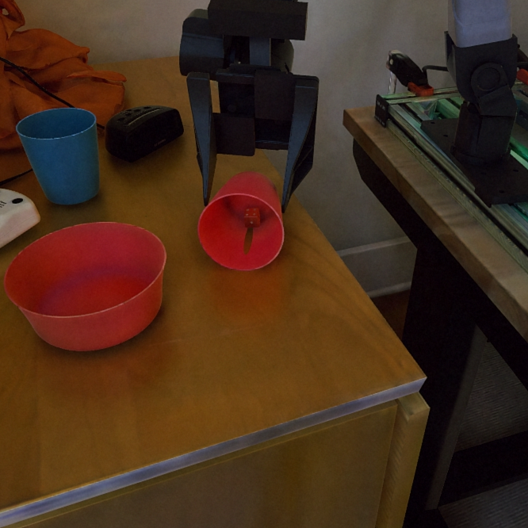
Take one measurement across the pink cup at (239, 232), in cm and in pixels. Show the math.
Actual size ≈ 9.2 cm
Edges: (216, 262), (276, 187)
Size in pixels = √((276 - 216)² + (262 - 187)²) = 96 px
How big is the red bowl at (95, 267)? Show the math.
Actual size ≈ 11.6 cm
Edges: (3, 286), (161, 286)
Size in pixels = 161 - 3 = 158 px
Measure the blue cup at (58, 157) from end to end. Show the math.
Actual size ≈ 10.4 cm
Edges: (54, 108), (63, 204)
Size in pixels = √((63 - 54)² + (204 - 108)²) = 96 px
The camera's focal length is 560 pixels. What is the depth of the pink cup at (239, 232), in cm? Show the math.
Distance = focal length × actual size / size in pixels = 560 × 9.2 / 96 = 53.7 cm
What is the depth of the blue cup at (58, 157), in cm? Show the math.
Distance = focal length × actual size / size in pixels = 560 × 10.4 / 96 = 60.7 cm
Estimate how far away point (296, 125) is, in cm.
53.3
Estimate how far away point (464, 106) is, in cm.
64.4
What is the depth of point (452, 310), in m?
0.693
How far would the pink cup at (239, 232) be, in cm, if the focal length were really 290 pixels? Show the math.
Distance = focal length × actual size / size in pixels = 290 × 9.2 / 96 = 27.8 cm
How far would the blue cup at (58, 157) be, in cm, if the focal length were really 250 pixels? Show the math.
Distance = focal length × actual size / size in pixels = 250 × 10.4 / 96 = 27.1 cm
